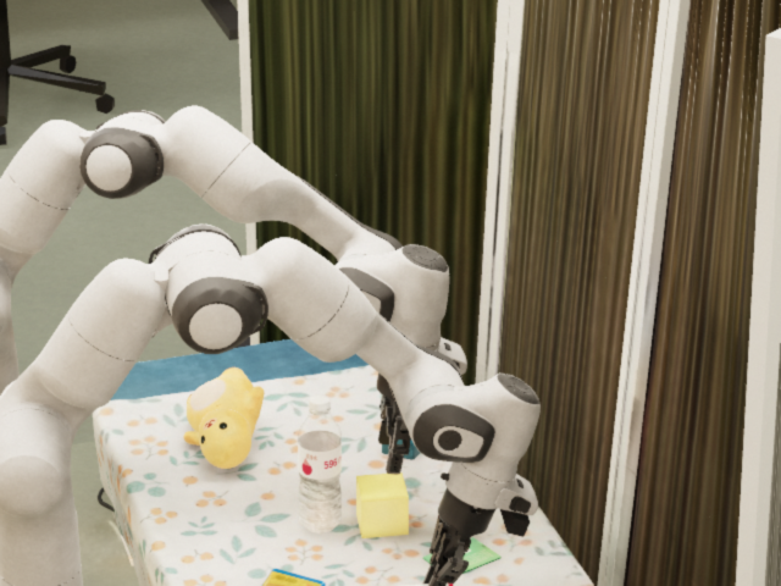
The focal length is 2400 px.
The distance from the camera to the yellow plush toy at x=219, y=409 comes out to 3.79 m.
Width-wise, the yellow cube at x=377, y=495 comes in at 0.08 m.
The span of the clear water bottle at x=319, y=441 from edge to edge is 0.06 m.
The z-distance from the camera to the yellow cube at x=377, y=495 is 3.59 m.
